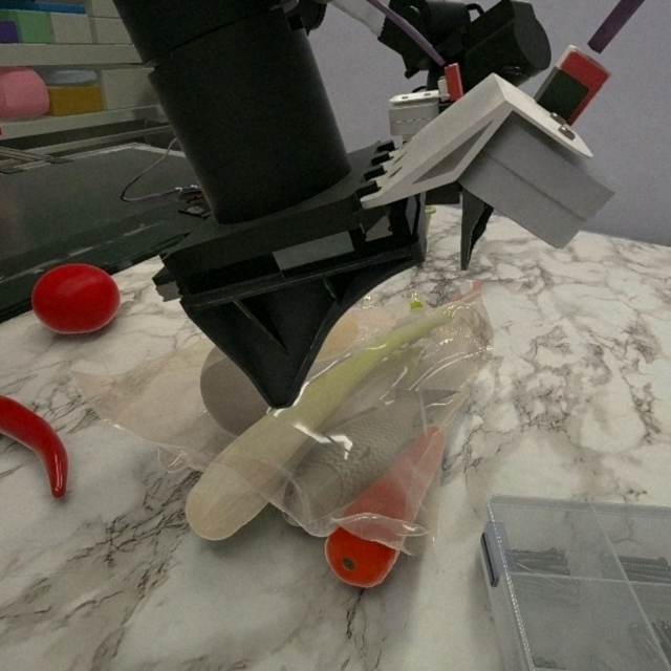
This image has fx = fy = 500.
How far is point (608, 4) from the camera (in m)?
0.83
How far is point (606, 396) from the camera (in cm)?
48.1
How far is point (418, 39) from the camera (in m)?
0.41
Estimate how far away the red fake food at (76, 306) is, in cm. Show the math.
Real size: about 7.3 cm
Edges: (76, 264), (76, 333)
Size in pixels = 333 - 264 = 69 px
Distance = focal length * real size / size in pixels = 500 * 7.3 / 69 = 52.9 cm
